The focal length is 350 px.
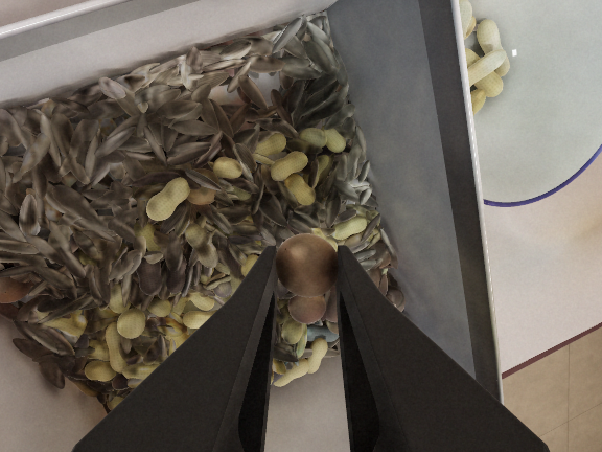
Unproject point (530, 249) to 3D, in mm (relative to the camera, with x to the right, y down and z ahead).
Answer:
(204, 21, 306)

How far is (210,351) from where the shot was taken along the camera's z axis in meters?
0.064

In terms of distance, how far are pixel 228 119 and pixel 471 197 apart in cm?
12.3

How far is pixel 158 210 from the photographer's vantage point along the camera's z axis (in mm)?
168

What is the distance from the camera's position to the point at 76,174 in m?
0.165

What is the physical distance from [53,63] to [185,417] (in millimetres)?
125

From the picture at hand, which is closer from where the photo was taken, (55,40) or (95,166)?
(55,40)

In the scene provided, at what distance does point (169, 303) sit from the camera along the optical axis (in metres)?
0.204

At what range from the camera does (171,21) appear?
0.382ft

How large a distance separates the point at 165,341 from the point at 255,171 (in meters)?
0.115

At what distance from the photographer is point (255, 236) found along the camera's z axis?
21.1 cm

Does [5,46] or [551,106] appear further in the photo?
[551,106]

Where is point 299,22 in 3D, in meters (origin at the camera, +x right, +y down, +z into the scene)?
(-0.001, -0.097, 0.164)

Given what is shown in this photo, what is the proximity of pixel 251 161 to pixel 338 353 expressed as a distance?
153 mm

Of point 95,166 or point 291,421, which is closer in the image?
point 95,166

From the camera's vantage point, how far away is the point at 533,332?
0.345m

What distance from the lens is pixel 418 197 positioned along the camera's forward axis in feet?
0.581
